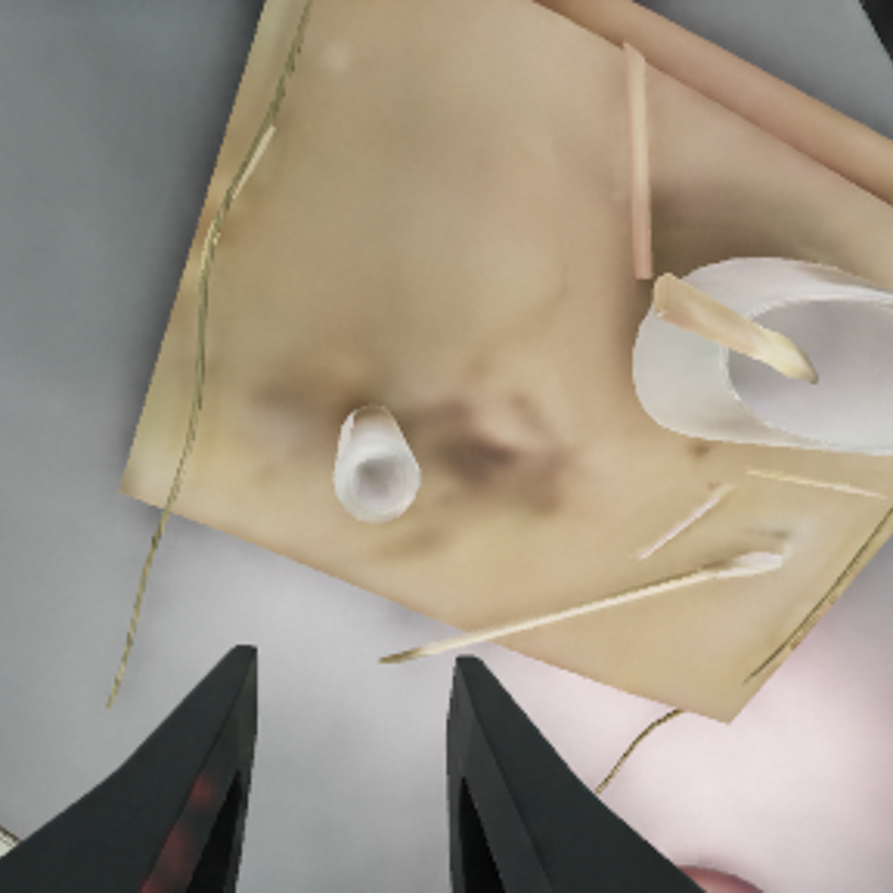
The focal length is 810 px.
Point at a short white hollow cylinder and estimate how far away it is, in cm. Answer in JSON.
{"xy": [364, 454], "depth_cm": 14.5}
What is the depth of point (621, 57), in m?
0.150
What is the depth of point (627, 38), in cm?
15.3
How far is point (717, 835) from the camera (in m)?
0.247
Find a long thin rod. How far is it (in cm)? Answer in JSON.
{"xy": [736, 568], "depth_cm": 18.9}
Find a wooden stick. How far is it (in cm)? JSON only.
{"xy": [683, 305], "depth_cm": 8.6}
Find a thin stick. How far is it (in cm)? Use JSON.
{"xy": [637, 85], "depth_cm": 14.9}
